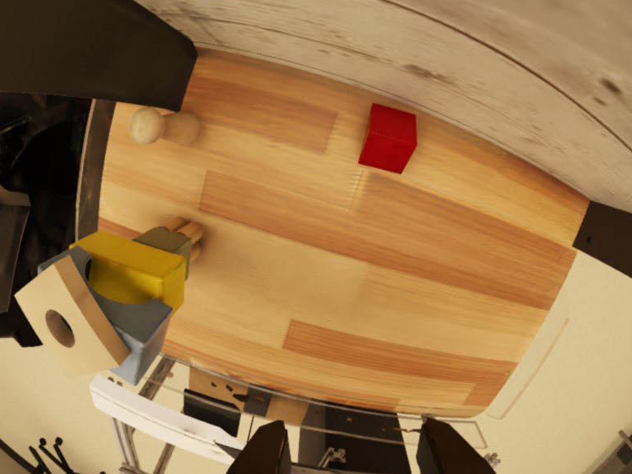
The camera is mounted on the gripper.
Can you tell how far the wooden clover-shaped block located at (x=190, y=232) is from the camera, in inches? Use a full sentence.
In this image, the depth of the wooden clover-shaped block located at (x=190, y=232) is roughly 7.4 inches.
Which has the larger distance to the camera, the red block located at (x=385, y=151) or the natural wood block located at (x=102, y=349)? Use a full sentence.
Of the red block located at (x=385, y=151) and the natural wood block located at (x=102, y=349), the one sitting further away is the red block.
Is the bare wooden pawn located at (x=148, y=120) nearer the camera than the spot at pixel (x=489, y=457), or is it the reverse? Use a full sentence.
The bare wooden pawn located at (x=148, y=120) and the spot at pixel (x=489, y=457) differ in depth, and the closer of them is the bare wooden pawn located at (x=148, y=120).
